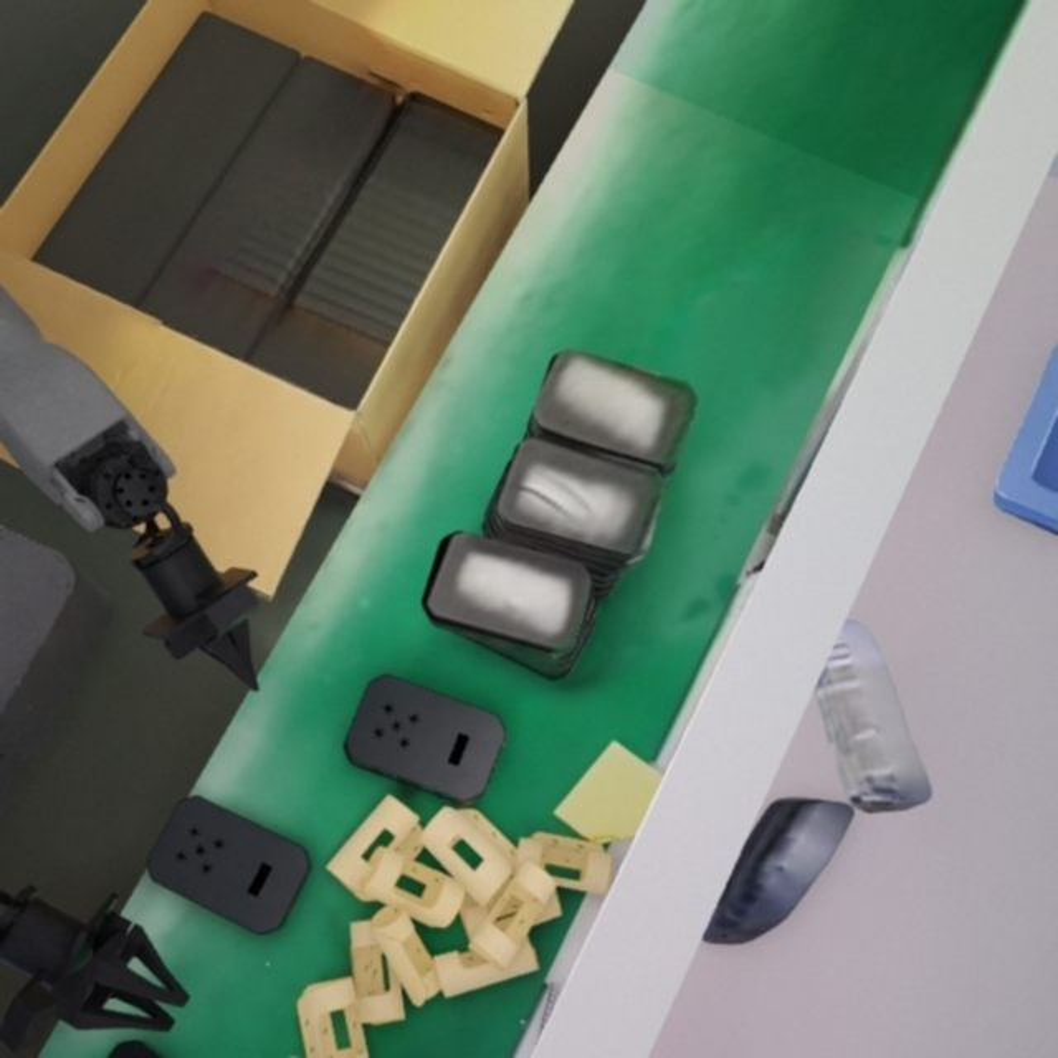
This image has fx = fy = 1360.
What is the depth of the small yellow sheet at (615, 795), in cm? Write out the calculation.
Physical span ≈ 9.7 cm
Edges: (582, 837), (644, 762)
Span in pixels = √((644 - 582)² + (837 - 762)²) = 97 px
Distance = focal length · physical span / span in pixels = 1360 · 9.7 / 97 = 136.0 cm
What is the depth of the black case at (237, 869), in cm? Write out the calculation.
Physical span ≈ 14.9 cm
Edges: (162, 831), (297, 899)
Span in pixels = √((297 - 162)² + (899 - 831)²) = 151 px
Distance = focal length · physical span / span in pixels = 1360 · 14.9 / 151 = 134.2 cm
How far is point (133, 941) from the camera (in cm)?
115.7
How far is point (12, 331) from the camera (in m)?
1.23
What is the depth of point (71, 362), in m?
1.21
